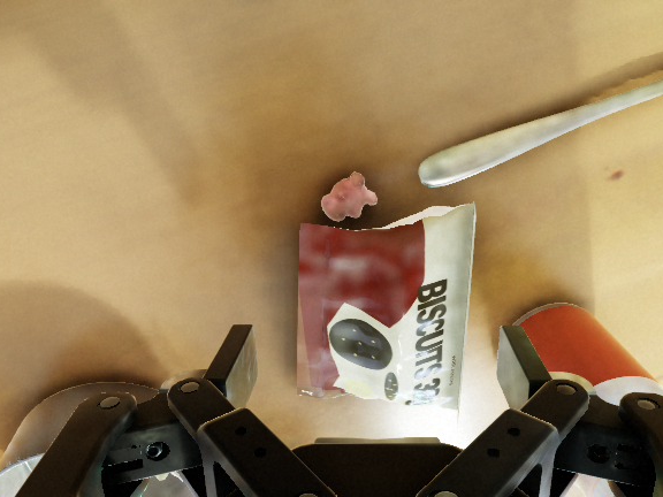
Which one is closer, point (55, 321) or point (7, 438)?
point (55, 321)

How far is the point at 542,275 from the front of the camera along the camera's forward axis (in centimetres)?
23.8

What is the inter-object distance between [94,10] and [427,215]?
12.7cm

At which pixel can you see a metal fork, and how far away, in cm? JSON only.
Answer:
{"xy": [484, 154], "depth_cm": 20.3}

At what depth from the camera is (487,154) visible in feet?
0.668

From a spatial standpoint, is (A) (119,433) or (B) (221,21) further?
(B) (221,21)

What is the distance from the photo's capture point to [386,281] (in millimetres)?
188

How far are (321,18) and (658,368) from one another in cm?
25.0

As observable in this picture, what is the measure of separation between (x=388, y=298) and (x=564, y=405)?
2.99 inches

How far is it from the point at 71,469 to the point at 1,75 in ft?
0.432

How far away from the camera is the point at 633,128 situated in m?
0.210

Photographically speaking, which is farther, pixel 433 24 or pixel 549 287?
pixel 549 287

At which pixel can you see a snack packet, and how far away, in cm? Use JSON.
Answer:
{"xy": [373, 334], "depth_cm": 20.2}

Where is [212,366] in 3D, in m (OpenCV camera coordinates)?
(-0.035, 0.035, 0.159)

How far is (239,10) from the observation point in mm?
177

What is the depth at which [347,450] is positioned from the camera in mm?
120

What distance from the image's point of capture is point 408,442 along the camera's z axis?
122 millimetres

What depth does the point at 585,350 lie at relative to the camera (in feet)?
0.692

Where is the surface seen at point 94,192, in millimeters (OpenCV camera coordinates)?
(-86, -20, 200)

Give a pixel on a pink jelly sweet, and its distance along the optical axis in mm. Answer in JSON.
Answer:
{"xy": [355, 196], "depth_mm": 203}
